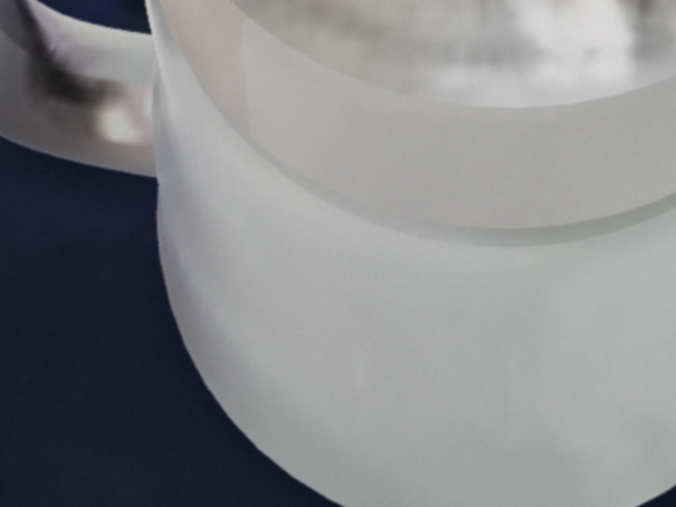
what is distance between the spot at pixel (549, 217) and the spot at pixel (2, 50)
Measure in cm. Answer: Straight line: 12.7 cm.
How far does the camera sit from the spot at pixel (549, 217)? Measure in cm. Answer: The depth is 34.4 cm.
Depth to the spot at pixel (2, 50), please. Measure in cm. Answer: About 45.3 cm from the camera.
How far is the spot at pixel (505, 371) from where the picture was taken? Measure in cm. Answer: Close to 39.2 cm.
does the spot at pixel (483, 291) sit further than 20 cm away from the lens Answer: yes
